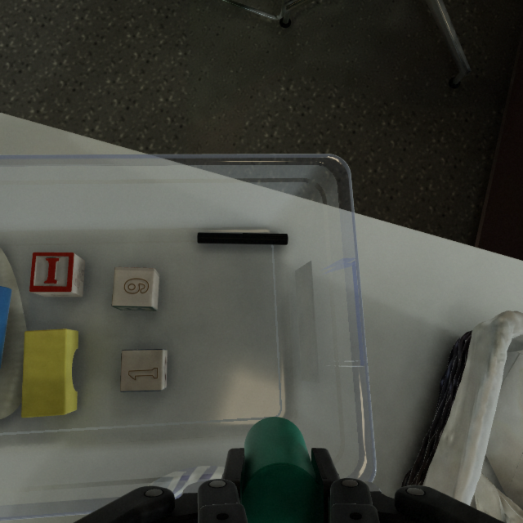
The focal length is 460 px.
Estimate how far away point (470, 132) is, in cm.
126.4
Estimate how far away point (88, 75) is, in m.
1.195
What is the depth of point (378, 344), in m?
0.386
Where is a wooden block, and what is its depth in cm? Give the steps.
Location: (150, 374)
Edges: (120, 370), (166, 370)
Size in pixels = 166 - 120 = 46 px
True size ≈ 3.4 cm
Depth = focal length * true size / size in pixels = 460 * 3.4 / 46 = 34.0 cm
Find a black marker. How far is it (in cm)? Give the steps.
Location: (279, 241)
Edges: (197, 237), (288, 239)
Size in pixels = sqrt((288 - 197)^2 + (239 - 237)^2) = 91 px
True size ≈ 7.5 cm
Depth = focal length * true size / size in pixels = 460 * 7.5 / 91 = 37.9 cm
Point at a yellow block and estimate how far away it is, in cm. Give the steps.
Location: (42, 348)
Edges: (49, 415), (50, 329)
Size in pixels = sqrt((50 - 49)^2 + (415 - 329)^2) = 86 px
True size ≈ 6.0 cm
Depth = focal length * true size / size in pixels = 460 * 6.0 / 86 = 32.1 cm
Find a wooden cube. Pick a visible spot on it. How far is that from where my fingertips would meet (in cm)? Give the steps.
Where the fingertips would meet: pixel (278, 473), depth ≈ 18.5 cm
Wooden cube: pixel (144, 288), depth ≈ 34.5 cm
Forward = object depth - fingertip depth = 34.5 - 18.5 = 16.0 cm
Right of the fingertips ≈ -9.4 cm
Down from the fingertips ≈ -6.4 cm
Total distance = sqrt(forward^2 + right^2 + down^2) = sqrt(16.0^2 + (-9.4)^2 + (-6.4)^2) = 19.6 cm
